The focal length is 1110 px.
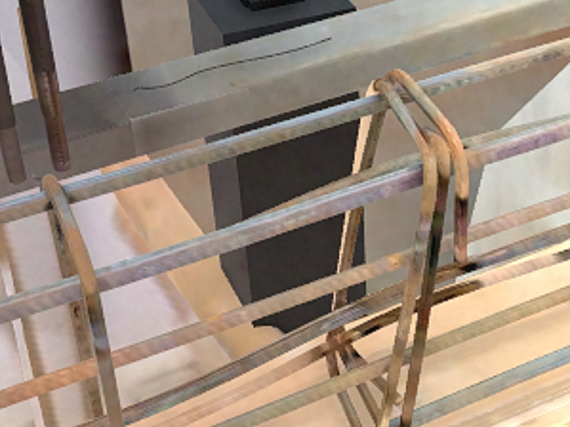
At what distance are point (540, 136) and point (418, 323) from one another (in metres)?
0.138

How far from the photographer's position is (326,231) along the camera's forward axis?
124.1 cm

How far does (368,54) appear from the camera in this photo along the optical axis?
101.7 cm

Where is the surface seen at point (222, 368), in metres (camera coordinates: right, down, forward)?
(-0.042, 0.105, 0.754)

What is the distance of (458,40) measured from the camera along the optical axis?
1.058 meters

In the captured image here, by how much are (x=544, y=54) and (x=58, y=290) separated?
14.14 inches

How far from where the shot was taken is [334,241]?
1252 millimetres

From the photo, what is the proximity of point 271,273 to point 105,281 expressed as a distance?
0.685 m

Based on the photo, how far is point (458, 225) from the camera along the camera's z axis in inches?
25.16

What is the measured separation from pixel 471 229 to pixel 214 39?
50.1 centimetres

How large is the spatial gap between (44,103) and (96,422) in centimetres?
26.0

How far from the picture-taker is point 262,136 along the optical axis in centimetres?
66.3

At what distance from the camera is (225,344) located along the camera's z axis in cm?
129.9

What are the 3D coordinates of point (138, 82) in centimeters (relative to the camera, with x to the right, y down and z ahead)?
(-13.2, -11.7, 99.5)

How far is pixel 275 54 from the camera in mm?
1015

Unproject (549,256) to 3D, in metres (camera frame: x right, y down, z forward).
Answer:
(0.205, 0.033, 0.851)

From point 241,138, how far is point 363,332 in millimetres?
217

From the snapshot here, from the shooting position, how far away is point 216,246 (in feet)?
1.922
